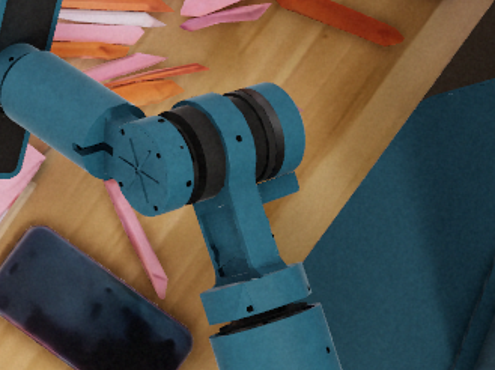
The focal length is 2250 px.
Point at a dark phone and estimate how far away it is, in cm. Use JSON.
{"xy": [71, 291], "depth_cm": 165.7}
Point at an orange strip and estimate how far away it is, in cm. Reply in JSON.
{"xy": [104, 51], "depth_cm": 168.2}
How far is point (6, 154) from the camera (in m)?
1.420
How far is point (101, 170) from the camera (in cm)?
131.9
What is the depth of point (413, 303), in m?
2.125
